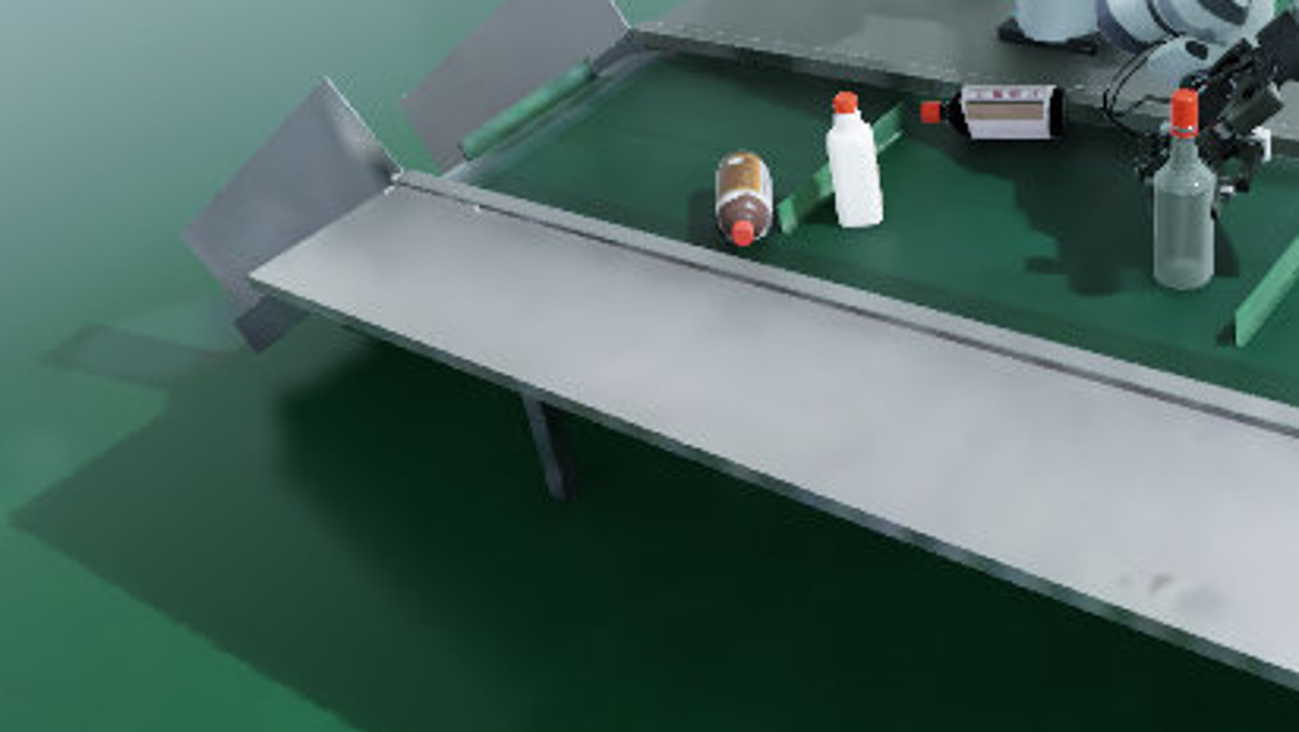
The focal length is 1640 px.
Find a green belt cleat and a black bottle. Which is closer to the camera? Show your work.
Green belt cleat: at (496, 134), depth ≈ 264.2 cm
Black bottle: at (1013, 102), depth ≈ 228.6 cm
Compare the depths: 228.6 < 264.2
Answer: black bottle
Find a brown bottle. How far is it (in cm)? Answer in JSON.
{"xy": [736, 194], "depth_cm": 218.0}
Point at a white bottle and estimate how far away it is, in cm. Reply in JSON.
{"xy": [859, 187], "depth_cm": 216.9}
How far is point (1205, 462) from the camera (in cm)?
167.5
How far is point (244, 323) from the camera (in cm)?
308.1
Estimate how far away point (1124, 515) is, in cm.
163.1
